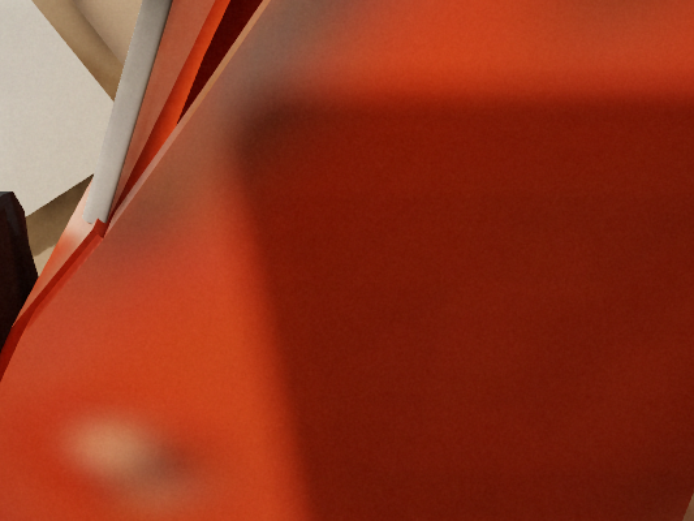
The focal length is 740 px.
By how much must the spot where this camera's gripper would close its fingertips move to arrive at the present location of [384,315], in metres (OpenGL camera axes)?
(0.000, 0.002, 0.031)

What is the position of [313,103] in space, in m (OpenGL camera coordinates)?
(-0.001, 0.007, -0.031)

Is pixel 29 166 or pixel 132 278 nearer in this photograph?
pixel 132 278

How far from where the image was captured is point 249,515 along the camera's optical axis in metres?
0.046

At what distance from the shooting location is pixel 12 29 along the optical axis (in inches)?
6.21

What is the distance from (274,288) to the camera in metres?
0.036

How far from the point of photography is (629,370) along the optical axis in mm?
39

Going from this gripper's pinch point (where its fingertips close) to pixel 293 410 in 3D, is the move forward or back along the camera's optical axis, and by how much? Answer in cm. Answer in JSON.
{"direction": "back", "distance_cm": 2.7}

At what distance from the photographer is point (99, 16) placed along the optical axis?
174 mm

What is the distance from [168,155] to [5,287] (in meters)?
0.036

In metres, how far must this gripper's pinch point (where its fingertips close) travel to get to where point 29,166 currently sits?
0.137

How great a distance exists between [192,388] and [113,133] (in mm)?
15

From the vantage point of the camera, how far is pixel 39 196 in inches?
7.12

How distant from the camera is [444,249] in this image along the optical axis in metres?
0.035

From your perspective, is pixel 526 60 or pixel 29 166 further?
pixel 29 166

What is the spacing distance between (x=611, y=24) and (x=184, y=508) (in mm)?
36

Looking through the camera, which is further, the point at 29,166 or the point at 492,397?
the point at 29,166

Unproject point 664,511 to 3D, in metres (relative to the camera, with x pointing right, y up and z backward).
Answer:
(0.019, -0.015, -0.046)

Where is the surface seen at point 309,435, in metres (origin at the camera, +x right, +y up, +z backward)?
(-0.002, -0.010, -0.042)

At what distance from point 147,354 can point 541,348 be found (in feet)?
0.067

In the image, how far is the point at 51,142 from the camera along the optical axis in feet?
0.567

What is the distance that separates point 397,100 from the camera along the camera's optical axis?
3.1 centimetres

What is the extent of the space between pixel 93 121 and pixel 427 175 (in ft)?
0.504
